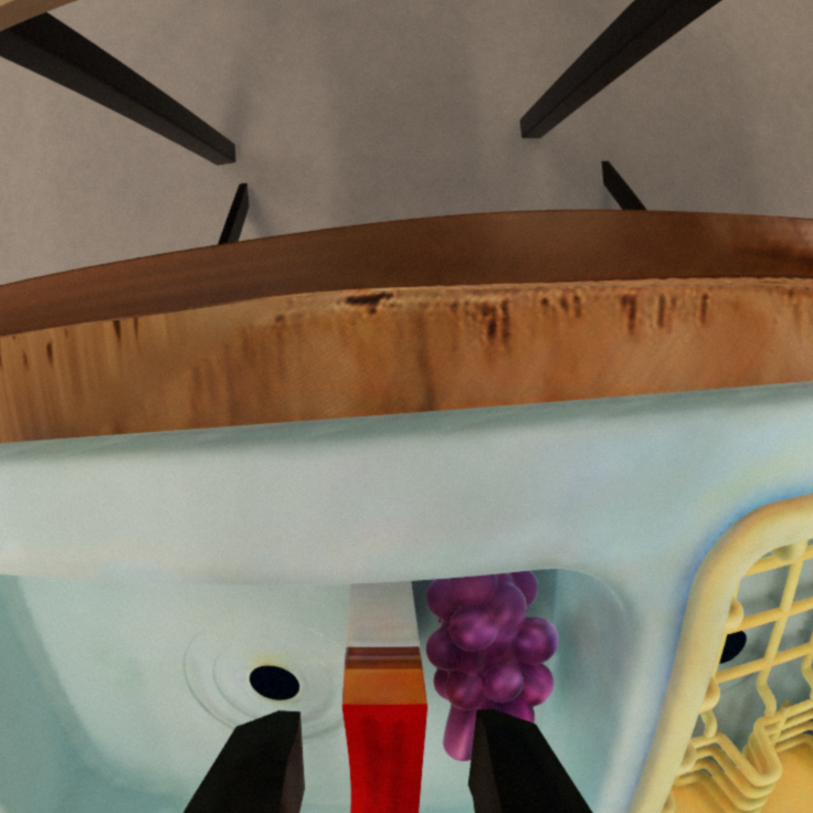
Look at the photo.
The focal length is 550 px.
From the hand's current position, the point at (677,270) is to the right.
The yellow dish rack at (781,799) sits 180 millimeters from the gripper's fingertips.
I need to move sideways to line up with the point at (484,639), and the move is 24 millimeters to the right.
The remaining forward travel before the fingers are even with the point at (677,270) is 92 millimeters.
In the tool frame, the point at (484,639)'s up/down displacement from the approach line is 15 millimeters up.
